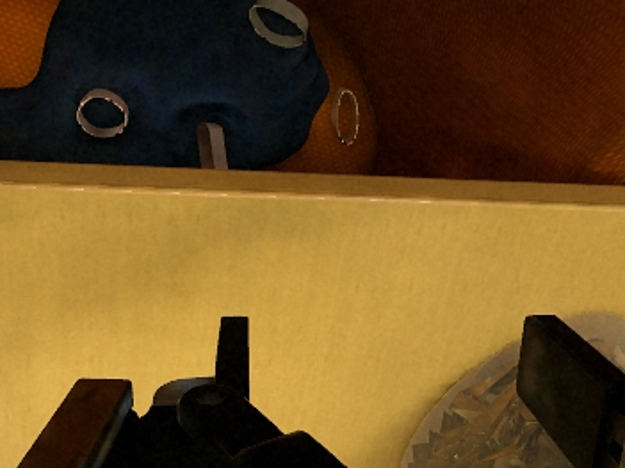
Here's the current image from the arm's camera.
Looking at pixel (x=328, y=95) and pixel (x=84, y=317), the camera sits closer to pixel (x=84, y=317).
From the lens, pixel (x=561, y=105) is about 45 cm away.
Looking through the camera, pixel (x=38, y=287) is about 31 cm away.
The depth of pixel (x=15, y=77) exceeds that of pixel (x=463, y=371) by 15 cm.
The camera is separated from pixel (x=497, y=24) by 46 cm.
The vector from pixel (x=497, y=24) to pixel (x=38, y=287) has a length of 34 cm.
